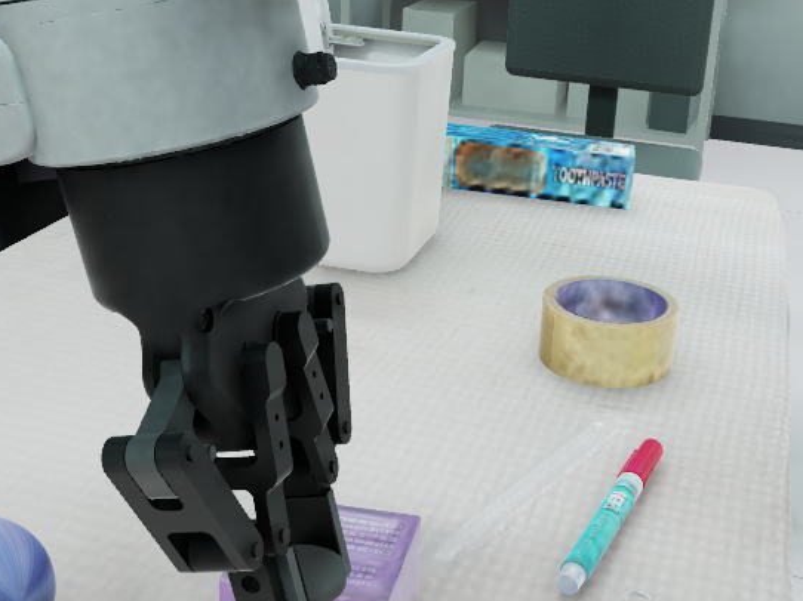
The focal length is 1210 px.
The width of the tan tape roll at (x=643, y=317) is 89 millimetres.
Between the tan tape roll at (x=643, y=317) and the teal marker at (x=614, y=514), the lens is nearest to the teal marker.
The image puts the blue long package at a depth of 1132 millimetres.
